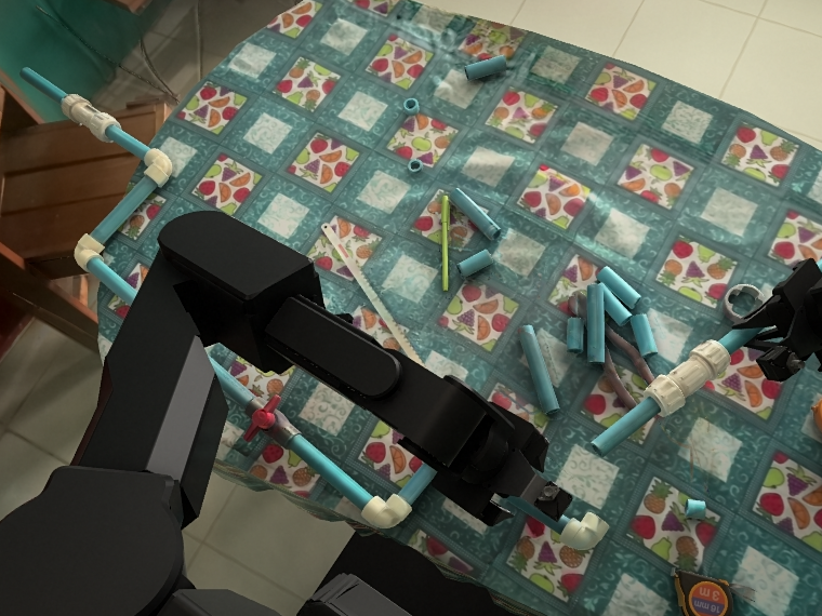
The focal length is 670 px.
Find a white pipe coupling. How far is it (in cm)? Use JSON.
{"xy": [691, 373], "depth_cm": 73.5}
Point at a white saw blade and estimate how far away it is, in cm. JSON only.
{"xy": [394, 325], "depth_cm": 91.0}
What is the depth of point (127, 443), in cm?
50.3
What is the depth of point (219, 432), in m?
0.585
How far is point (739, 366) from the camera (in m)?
0.853
